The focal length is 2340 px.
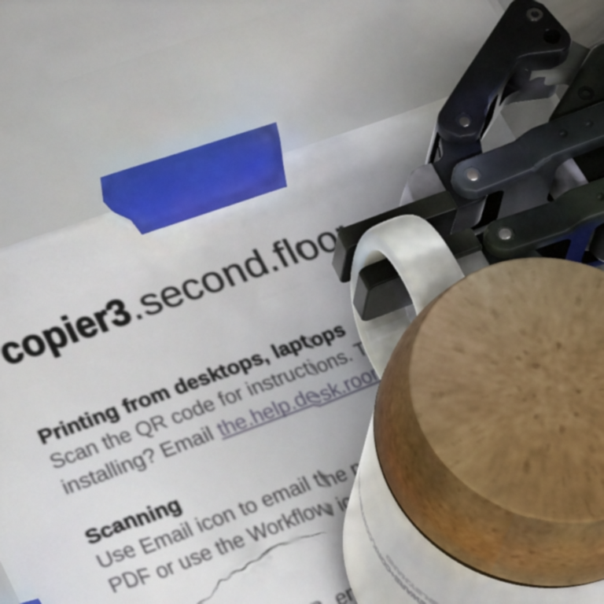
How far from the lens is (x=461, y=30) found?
2.626 ft

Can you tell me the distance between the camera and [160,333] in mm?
727

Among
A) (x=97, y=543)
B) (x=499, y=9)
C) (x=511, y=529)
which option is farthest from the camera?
(x=499, y=9)

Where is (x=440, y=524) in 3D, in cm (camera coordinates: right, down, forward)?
(3.6, 5.7, 60.0)

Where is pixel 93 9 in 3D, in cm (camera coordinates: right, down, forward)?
(-7.0, -9.8, 78.1)

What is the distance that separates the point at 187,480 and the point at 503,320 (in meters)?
0.140

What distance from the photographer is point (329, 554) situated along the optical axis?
2.299 ft

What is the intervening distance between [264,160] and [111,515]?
136mm

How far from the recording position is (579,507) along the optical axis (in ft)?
1.917

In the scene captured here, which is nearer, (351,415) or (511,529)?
(511,529)

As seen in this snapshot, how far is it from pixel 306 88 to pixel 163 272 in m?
0.087

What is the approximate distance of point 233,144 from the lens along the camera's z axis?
0.764 m

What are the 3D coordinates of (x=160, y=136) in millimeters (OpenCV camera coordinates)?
(-46, -54, 761)

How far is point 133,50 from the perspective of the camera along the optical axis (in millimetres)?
775

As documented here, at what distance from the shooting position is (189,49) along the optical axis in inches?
30.67

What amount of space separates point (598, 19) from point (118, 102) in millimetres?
228

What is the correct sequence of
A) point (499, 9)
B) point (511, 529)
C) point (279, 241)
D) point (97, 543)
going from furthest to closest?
1. point (499, 9)
2. point (279, 241)
3. point (97, 543)
4. point (511, 529)

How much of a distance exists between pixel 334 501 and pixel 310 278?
0.077 m

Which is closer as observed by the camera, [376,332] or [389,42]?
[376,332]

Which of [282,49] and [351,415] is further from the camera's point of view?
[282,49]

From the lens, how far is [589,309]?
61.1 cm

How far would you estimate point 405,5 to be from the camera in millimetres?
801

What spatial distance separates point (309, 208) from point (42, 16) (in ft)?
0.365
